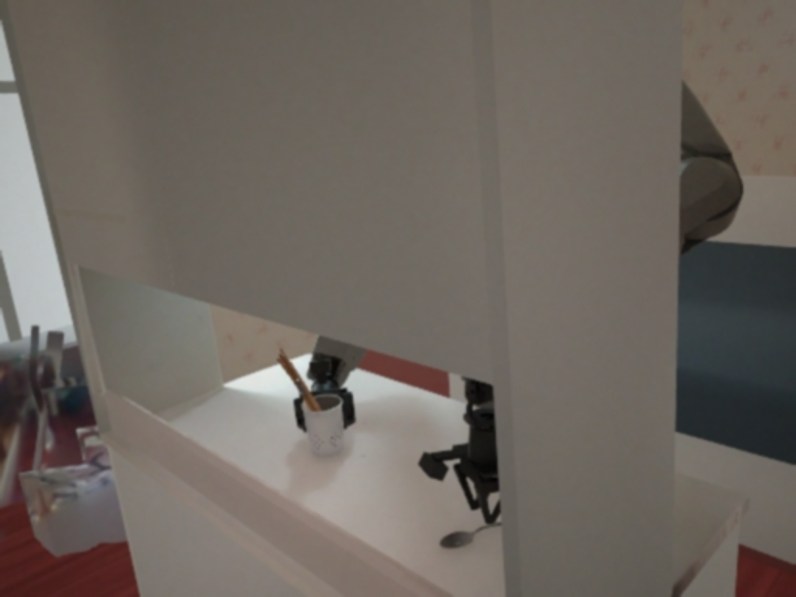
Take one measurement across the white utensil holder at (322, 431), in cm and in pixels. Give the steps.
Physical size ≈ 12.6 cm
Opposite edges: (321, 395), (326, 456)
Apparent size = √((326 − 321)² + (456 − 395)²) = 61 px
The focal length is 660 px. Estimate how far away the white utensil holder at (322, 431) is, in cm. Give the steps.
Depth = focal length × physical size / apparent size = 660 × 12.6 / 61 = 136.3 cm
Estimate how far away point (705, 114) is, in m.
1.04
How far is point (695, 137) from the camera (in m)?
1.02
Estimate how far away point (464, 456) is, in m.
0.98
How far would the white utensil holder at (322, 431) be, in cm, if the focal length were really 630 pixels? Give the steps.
Depth = focal length × physical size / apparent size = 630 × 12.6 / 61 = 130.1 cm
